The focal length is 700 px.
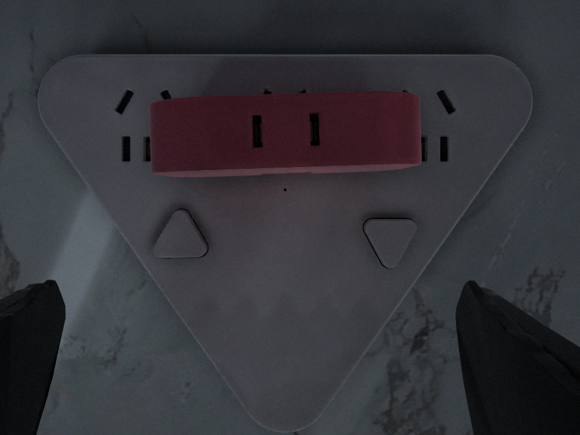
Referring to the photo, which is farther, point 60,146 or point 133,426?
point 133,426

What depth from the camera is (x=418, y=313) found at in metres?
0.261

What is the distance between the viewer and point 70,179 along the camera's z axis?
25.0 centimetres

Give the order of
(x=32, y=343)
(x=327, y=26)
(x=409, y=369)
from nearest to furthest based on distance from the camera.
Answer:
(x=32, y=343)
(x=327, y=26)
(x=409, y=369)

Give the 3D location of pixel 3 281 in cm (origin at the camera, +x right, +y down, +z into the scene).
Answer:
(-10.6, 2.3, 25.9)

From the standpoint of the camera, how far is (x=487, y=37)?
238mm

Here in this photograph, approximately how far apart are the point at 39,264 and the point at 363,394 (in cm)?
13.1

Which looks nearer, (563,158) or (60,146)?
(60,146)

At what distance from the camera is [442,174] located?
0.212 meters

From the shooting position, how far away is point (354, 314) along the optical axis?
213 millimetres

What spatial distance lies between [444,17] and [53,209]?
153 millimetres

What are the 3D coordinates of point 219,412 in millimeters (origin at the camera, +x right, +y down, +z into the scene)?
(-27, 76, 271)

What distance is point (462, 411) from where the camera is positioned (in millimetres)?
271

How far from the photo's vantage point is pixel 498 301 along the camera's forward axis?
5.35 inches

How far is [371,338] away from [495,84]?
0.282ft

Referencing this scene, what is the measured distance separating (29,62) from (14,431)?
0.152 metres

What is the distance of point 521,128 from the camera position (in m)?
0.212
